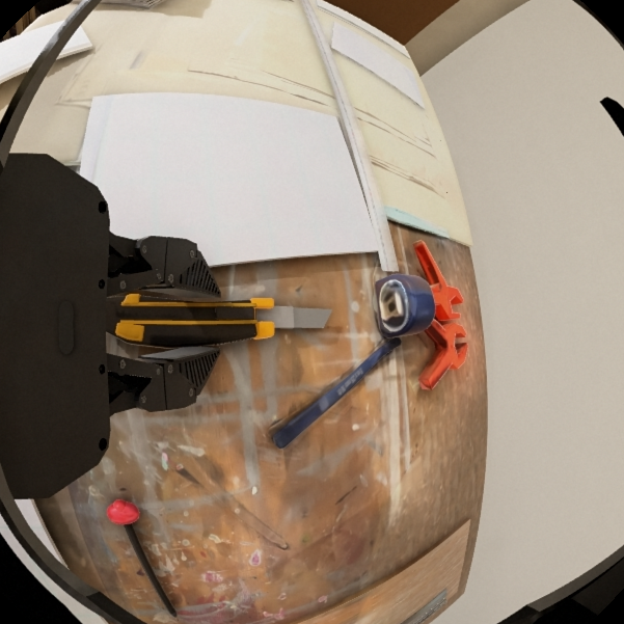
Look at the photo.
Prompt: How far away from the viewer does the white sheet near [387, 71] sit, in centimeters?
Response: 46.5 centimeters

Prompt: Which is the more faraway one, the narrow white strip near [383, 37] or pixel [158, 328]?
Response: the narrow white strip near [383, 37]

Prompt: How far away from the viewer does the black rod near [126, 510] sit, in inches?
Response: 5.6 inches

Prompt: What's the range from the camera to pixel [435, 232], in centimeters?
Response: 39.3 centimeters

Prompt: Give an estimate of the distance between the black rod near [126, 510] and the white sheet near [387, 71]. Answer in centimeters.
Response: 81.4 centimeters

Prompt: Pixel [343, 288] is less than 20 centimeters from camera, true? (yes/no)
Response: no

